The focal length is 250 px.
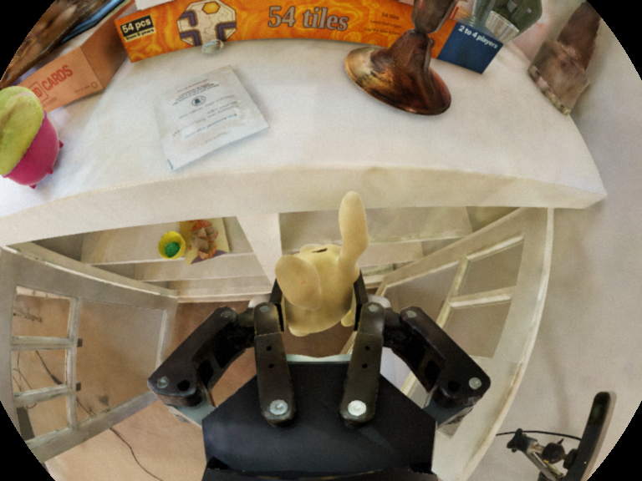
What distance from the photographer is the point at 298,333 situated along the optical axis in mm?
168

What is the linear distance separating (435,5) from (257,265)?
2.520 feet

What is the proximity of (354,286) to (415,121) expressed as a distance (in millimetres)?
121

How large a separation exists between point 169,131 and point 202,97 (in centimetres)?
3.3

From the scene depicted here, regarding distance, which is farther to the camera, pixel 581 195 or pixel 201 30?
pixel 581 195

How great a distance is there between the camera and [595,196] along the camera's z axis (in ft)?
0.684

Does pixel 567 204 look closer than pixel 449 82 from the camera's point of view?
No

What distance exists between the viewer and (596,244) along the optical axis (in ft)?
0.790

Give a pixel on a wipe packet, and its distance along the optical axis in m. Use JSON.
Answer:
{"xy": [182, 123], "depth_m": 0.123}

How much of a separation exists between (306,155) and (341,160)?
0.064 ft

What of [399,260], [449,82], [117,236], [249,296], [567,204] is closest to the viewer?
[449,82]

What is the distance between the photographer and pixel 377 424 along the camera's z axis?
0.064 metres

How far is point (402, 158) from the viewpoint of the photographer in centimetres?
13.9

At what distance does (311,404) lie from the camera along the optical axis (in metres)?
0.073

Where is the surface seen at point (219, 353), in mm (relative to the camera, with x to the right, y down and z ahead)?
(-53, 59, 112)

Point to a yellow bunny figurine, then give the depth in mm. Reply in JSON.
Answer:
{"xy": [302, 286], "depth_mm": 103}

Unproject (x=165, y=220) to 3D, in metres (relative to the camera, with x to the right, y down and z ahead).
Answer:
(-0.119, -0.016, 0.164)

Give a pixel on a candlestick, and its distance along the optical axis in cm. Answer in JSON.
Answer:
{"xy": [374, 69], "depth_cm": 14.8}

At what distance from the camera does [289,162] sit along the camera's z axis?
12.7 centimetres

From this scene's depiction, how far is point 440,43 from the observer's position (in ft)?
0.556
